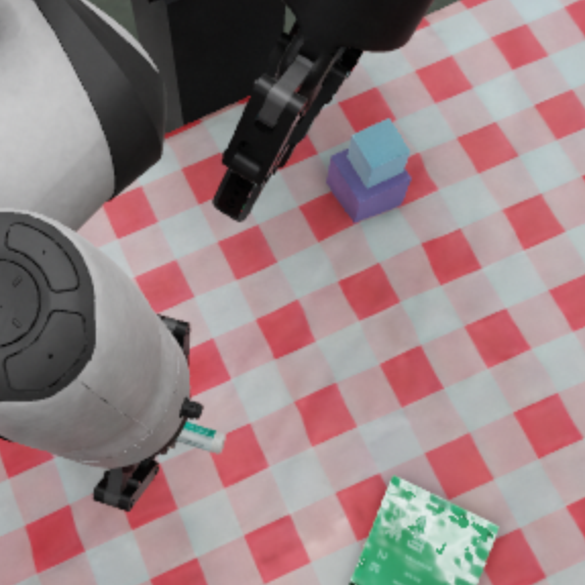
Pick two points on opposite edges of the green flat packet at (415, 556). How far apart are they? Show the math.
Actual size ≈ 8.7 cm
Edge pixels: (368, 538), (478, 582)
Size in the image = √((478 - 368)² + (582 - 538)²) = 118 px
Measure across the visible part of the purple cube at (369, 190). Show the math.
Actual size ≈ 6.9 cm
Edge pixels: (326, 177), (401, 201)
Size in the image = √((401 - 326)² + (201 - 177)²) = 79 px
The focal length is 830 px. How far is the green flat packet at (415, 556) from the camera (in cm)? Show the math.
Depth = focal length · actual size / size in the image = 830 · 8.7 / 118 = 61.2 cm
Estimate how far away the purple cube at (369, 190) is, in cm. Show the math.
Depth = focal length · actual size / size in the image = 830 · 6.9 / 79 = 72.5 cm
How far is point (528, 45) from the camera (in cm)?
79.9
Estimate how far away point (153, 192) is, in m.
0.769
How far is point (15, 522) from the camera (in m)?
0.678
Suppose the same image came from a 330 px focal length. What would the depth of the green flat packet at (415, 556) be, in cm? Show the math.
Depth = focal length · actual size / size in the image = 330 · 8.7 / 118 = 24.3 cm
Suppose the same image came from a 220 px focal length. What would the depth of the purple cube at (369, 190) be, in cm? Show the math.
Depth = focal length · actual size / size in the image = 220 · 6.9 / 79 = 19.2 cm
